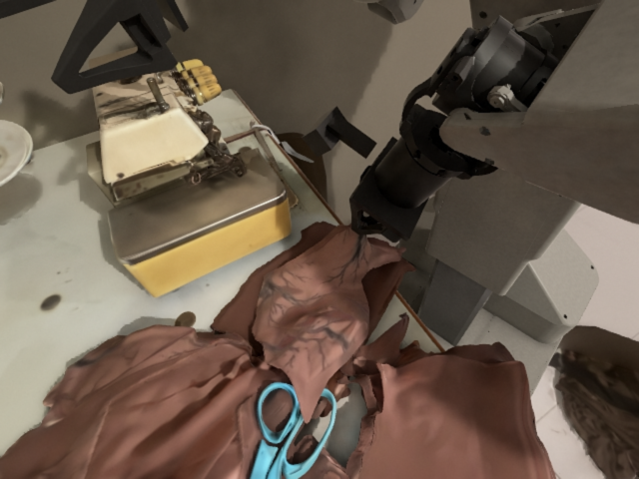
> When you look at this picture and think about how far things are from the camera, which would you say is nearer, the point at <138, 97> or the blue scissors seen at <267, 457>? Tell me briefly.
The blue scissors seen at <267, 457> is the nearer one.
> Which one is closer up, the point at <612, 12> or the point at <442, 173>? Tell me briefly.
That would be the point at <612, 12>.
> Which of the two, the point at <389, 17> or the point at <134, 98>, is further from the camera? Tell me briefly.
Farther: the point at <389, 17>
